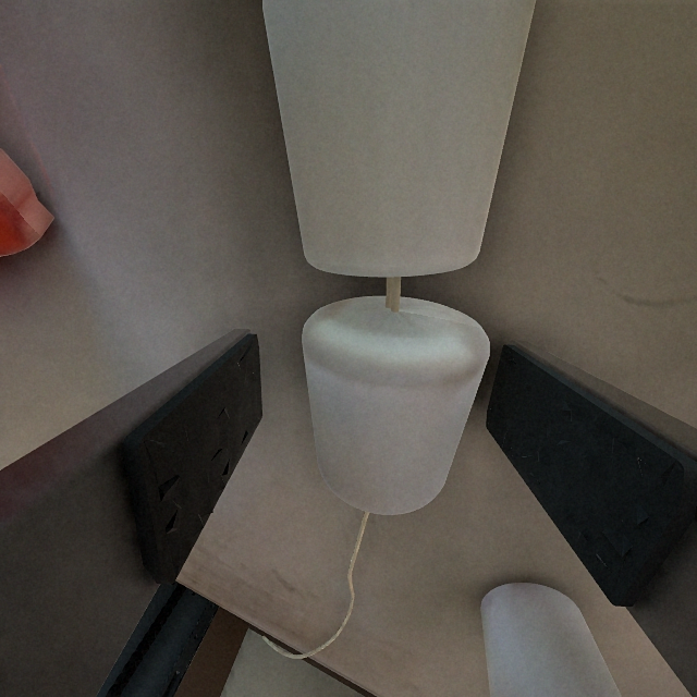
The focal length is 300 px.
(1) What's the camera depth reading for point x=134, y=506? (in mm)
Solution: That's 36 millimetres.
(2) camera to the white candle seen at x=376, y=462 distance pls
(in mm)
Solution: 57 millimetres, roughly.
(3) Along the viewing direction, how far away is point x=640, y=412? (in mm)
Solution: About 43 millimetres from the camera.
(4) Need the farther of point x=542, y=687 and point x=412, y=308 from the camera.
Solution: My answer is point x=542, y=687.
